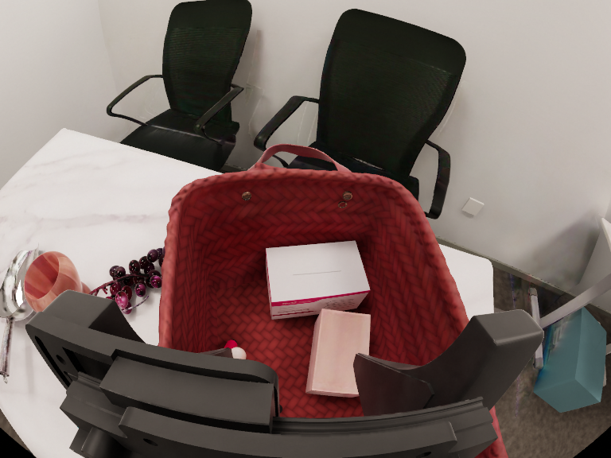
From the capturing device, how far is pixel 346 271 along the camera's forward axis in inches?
13.29

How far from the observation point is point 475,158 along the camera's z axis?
967mm

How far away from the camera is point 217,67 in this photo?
0.90 meters

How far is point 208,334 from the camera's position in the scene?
31.2 cm

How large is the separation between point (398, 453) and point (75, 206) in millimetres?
645

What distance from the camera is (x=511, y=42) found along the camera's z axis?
57.1 centimetres

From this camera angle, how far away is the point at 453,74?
69.4 cm

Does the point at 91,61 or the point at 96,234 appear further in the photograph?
the point at 91,61

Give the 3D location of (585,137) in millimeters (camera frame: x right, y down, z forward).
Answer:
(1154, -375, 631)

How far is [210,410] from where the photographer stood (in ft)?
0.10

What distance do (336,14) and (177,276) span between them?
1.00 metres

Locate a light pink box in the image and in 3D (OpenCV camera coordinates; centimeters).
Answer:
(323, 374), at (1.9, 15.8, 26.3)

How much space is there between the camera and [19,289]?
0.940 ft

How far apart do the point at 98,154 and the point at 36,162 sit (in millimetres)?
266

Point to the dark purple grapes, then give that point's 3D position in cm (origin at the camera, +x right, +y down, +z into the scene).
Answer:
(124, 300), at (-25.2, 9.9, 30.9)

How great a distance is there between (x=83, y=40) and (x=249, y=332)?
1.82 metres

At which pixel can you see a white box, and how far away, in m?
(307, 284), 0.321 m

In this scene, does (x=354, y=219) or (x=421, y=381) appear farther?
(x=354, y=219)

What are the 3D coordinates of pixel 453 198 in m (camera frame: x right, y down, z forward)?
(0.712, -0.147, 1.158)
